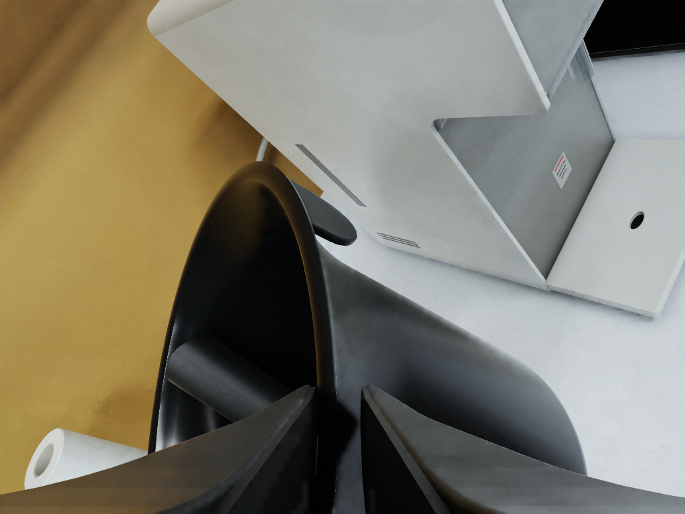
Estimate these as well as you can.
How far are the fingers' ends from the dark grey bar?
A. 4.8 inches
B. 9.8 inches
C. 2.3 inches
A
